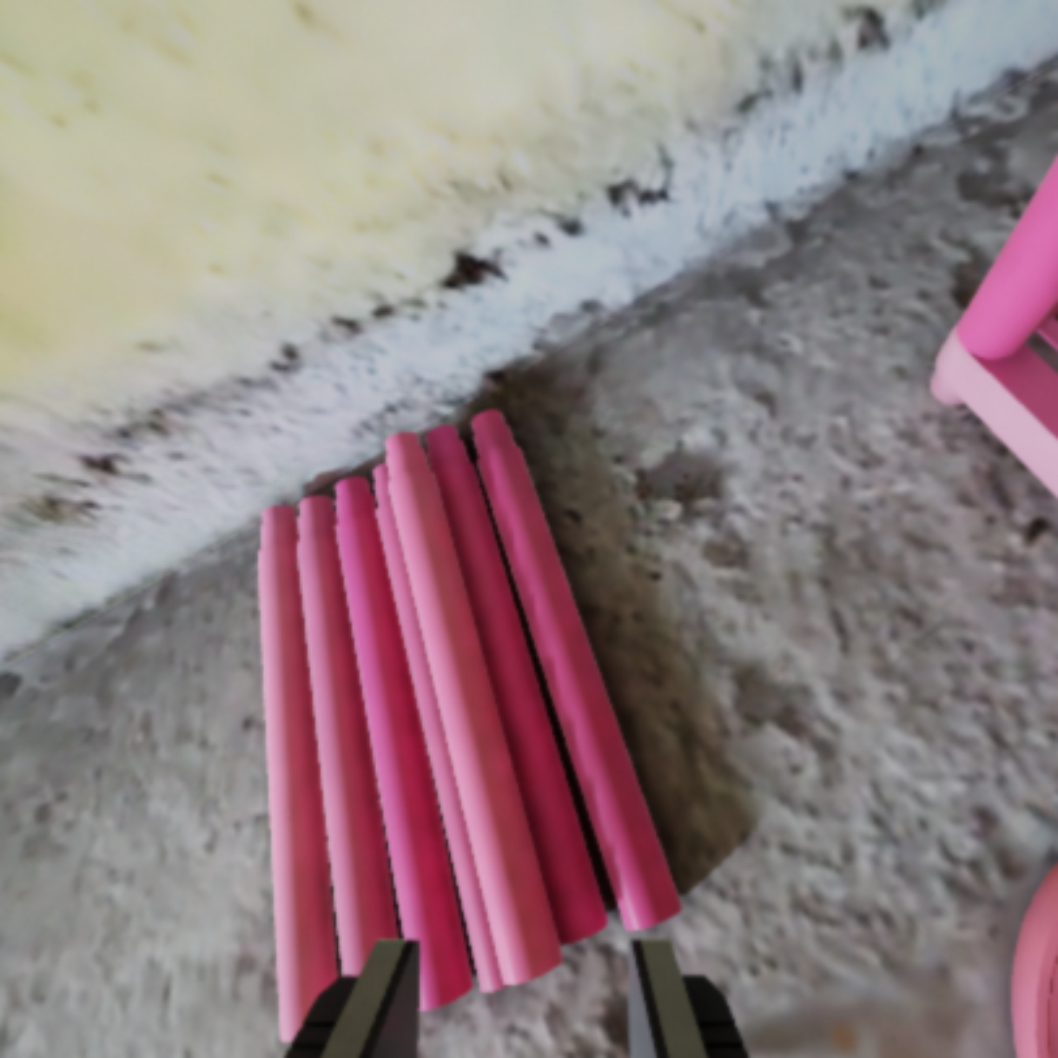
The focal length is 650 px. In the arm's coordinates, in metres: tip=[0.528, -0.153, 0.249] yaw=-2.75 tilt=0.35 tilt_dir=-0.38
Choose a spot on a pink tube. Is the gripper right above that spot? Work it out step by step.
Pink tube: pixel (587, 710)
Going straight down, the gripper lands at: (656, 819)
Gap right in the picture ≈ -0.025 m
Gap up in the picture ≈ 0.046 m
Picture right, in the arm's axes = (cos(yaw), sin(yaw)) = (cos(-2.75), sin(-2.75)) = (-0.924, -0.382)
Picture up, in the arm's axes = (-sin(yaw), cos(yaw)) = (0.382, -0.924)
Move = gap right × picture right + gap up × picture up = -0.025 × (-0.924, -0.382) + 0.046 × (0.382, -0.924) = (0.041, -0.033) m
New position = tip + move = (0.528, -0.153) + (0.041, -0.033) = (0.569, -0.186) m
Distance to move = √(0.041² + (-0.033)²) = 0.053 m
Lined up (within 0.02 m)? 0.053 ≥ 0.02, so no
